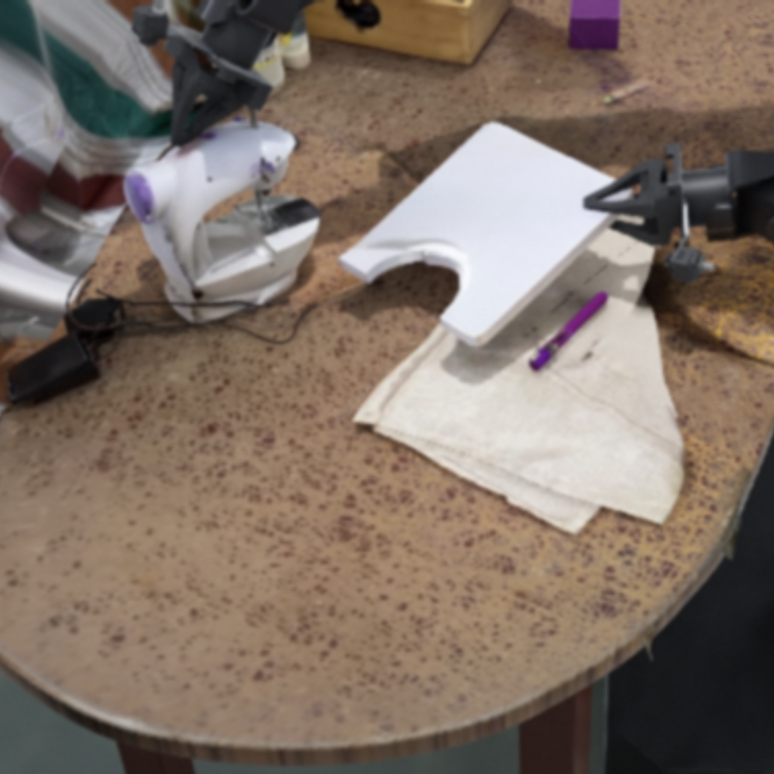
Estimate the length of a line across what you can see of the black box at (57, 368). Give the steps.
Real span ~ 8.9 cm
Endpoints: (10, 392), (90, 352)
Span in the image = sqrt((90 - 10)**2 + (392 - 352)**2) = 89 px
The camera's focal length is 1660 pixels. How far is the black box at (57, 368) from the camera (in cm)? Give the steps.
Distance = focal length * real span / span in the image = 1660 * 8.9 / 89 = 166.0 cm
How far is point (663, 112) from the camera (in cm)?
200.1
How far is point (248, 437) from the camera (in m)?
1.59
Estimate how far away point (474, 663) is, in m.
1.39
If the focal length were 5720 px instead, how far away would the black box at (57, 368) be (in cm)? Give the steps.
Distance = focal length * real span / span in the image = 5720 * 8.9 / 89 = 572.0 cm
